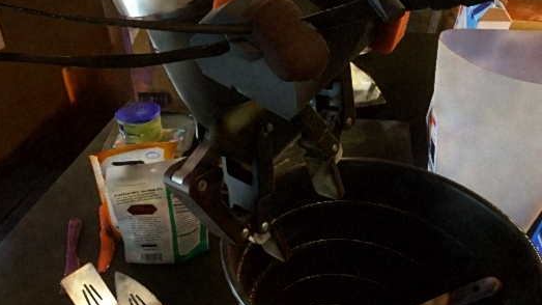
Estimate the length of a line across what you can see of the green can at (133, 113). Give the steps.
True size ≈ 9.3 cm
Edges: (115, 113), (160, 113)
Size in the image = 160 - 115 = 45 px
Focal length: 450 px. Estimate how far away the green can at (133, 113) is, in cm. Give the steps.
Distance = focal length · true size / size in the image = 450 · 9.3 / 45 = 93.0 cm
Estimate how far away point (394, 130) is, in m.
1.02
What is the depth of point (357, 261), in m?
0.58
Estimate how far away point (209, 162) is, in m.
0.24
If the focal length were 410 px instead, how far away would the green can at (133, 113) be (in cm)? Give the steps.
Distance = focal length · true size / size in the image = 410 · 9.3 / 45 = 84.7 cm
